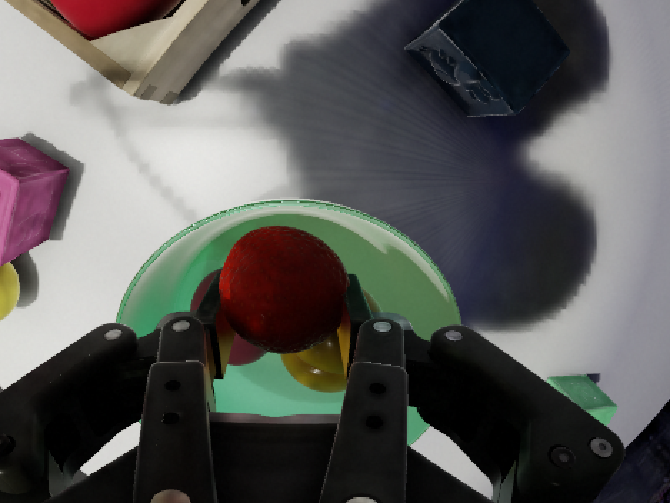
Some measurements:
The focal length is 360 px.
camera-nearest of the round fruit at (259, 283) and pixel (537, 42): the round fruit at (259, 283)
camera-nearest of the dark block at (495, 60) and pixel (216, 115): the dark block at (495, 60)
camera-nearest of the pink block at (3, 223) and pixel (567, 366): the pink block at (3, 223)
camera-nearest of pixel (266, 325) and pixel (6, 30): pixel (266, 325)
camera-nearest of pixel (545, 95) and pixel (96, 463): pixel (545, 95)
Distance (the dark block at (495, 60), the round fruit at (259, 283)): 14.1 cm
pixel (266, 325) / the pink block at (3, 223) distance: 16.4 cm
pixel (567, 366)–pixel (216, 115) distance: 33.6 cm
